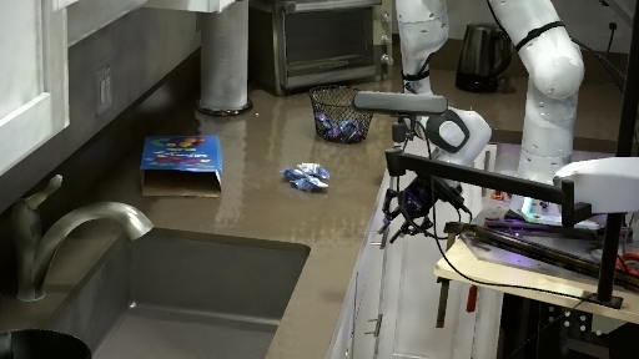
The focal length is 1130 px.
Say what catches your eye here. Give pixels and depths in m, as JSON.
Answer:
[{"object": "dark electric kettle", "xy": [477, 50], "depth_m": 3.412}, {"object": "grey cylinder", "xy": [221, 34], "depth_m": 3.013}, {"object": "sink faucet", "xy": [29, 268], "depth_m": 1.940}]

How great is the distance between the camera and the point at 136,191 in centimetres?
250.1

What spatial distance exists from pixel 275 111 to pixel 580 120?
877 mm

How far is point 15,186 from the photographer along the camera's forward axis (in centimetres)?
211.1

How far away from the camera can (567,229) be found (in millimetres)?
2450

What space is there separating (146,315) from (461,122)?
82.6cm

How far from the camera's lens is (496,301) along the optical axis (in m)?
3.313

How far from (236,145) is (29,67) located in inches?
59.49

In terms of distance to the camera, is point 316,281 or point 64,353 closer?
point 64,353

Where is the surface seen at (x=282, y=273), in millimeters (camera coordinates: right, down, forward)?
(-75, 192, 2305)

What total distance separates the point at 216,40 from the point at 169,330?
3.291ft

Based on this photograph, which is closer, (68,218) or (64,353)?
(64,353)

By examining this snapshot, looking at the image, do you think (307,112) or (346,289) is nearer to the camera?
(346,289)

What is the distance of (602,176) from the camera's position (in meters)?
1.991

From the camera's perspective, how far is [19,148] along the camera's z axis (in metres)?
1.317

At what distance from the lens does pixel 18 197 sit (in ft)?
6.982

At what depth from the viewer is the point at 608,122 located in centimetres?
322.7

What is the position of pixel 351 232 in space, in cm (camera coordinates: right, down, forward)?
(6.6, 11.0, 234.2)
